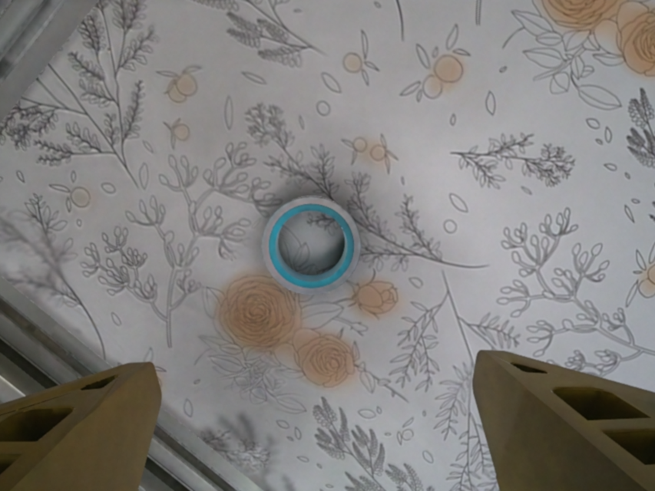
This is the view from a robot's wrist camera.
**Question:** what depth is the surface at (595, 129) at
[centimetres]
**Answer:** Somewhere near 17.2 centimetres.

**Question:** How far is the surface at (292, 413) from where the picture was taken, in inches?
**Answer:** Estimated at 7.4 inches.

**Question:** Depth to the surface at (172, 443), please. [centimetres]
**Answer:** It's 21.6 centimetres away.

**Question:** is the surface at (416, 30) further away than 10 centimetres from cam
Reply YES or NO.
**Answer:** YES

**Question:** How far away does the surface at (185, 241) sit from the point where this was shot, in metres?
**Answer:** It's 0.172 metres away.

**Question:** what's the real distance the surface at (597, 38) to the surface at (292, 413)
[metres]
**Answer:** Around 0.221 metres, point to point.

